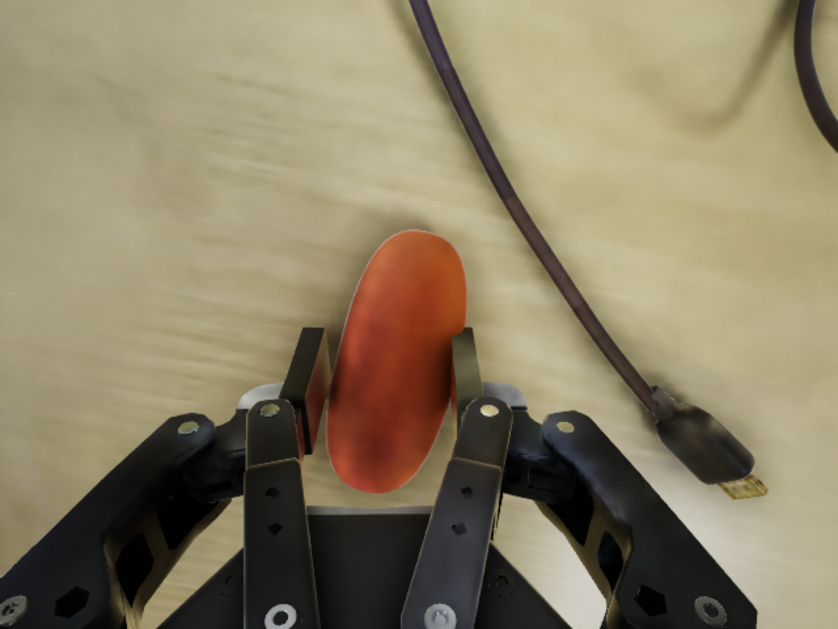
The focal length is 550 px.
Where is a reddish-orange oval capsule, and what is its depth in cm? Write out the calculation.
Location: (403, 349)
Edge pixels: (367, 492), (425, 232)
Span in pixels = √((425 − 367)² + (492 − 232)²) = 266 px
Real span ≈ 8.3 cm
Distance = focal length × real span / span in pixels = 550 × 8.3 / 266 = 17.2 cm
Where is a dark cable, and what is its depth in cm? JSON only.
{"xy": [711, 454], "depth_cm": 18.3}
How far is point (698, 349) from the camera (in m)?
0.201
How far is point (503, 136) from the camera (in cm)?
19.6
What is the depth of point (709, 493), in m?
0.204
